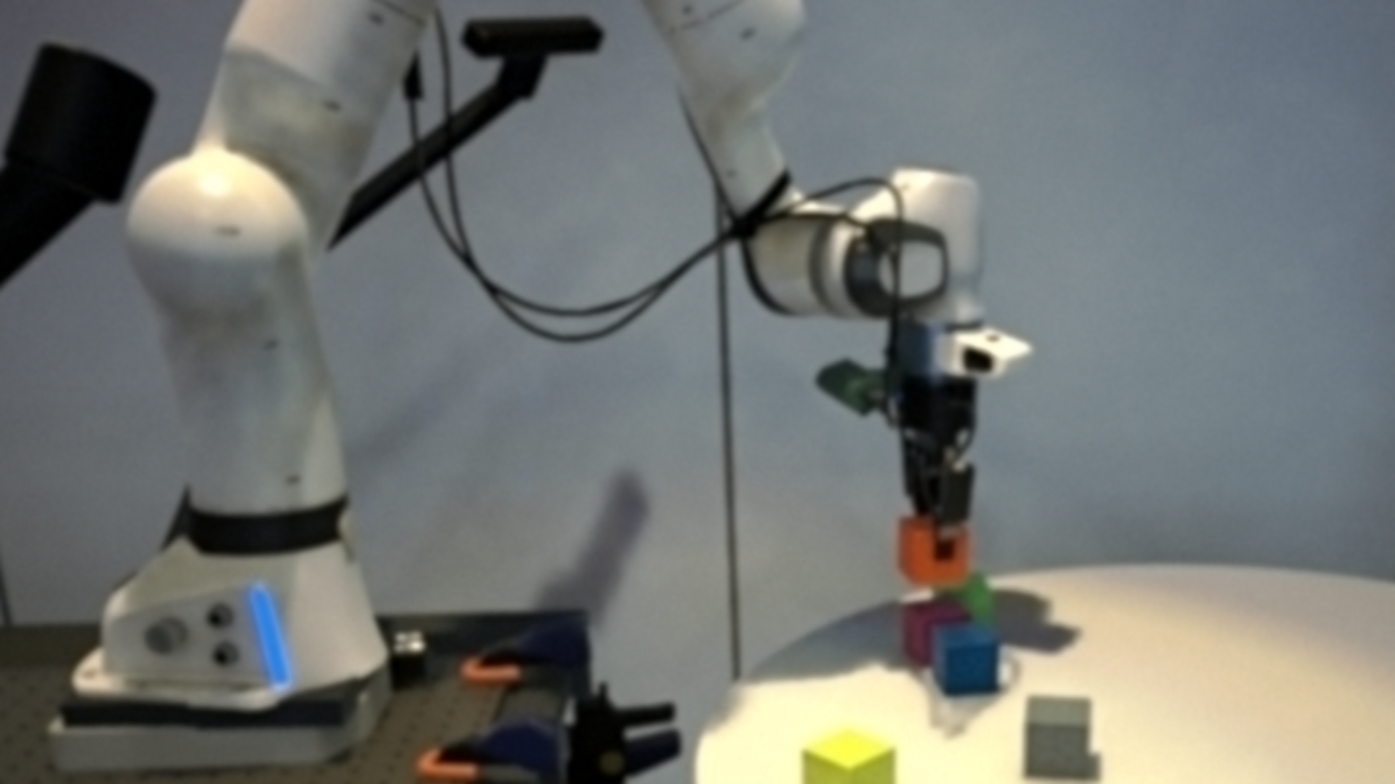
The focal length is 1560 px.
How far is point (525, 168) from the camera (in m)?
2.011
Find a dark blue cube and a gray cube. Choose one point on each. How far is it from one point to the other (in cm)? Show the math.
Dark blue cube: pixel (971, 665), depth ~ 143.8 cm
Gray cube: pixel (1050, 745), depth ~ 127.5 cm
Offset across the image ~ 8.4 cm
Depth offset = 143.8 - 127.5 = 16.3 cm
Distance = sqrt(offset across the image**2 + depth offset**2) = sqrt(8.4**2 + 16.3**2) = 18.3 cm
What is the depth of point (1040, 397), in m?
2.179
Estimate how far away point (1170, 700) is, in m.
1.447
